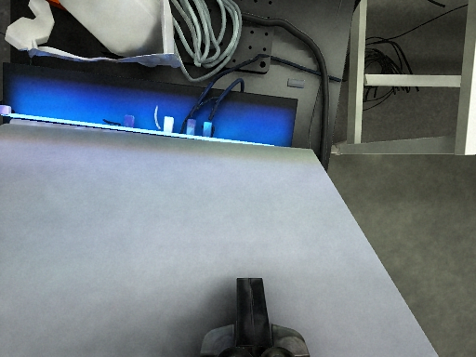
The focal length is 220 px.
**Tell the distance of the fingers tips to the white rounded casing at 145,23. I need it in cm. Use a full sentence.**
Right now, the white rounded casing at 145,23 is 34.8 centimetres from the gripper tips.

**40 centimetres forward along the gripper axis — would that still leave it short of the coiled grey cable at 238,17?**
Nope

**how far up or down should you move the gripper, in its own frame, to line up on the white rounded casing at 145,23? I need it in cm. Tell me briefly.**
The gripper should go 23.3 centimetres up.

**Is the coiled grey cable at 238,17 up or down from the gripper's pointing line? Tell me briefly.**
Move up.

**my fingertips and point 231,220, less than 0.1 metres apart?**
Yep

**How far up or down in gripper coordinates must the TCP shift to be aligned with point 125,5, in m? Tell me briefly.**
The gripper should go 0.254 metres up.

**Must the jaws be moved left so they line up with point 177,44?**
Yep

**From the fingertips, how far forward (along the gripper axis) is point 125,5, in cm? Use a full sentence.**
Only counting the approach direction, point 125,5 is forward of the fingertip plane by 22.3 centimetres.

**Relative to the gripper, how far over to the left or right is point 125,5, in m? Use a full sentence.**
The side offset from the fingertips to point 125,5 works out to 0.154 metres to the left.

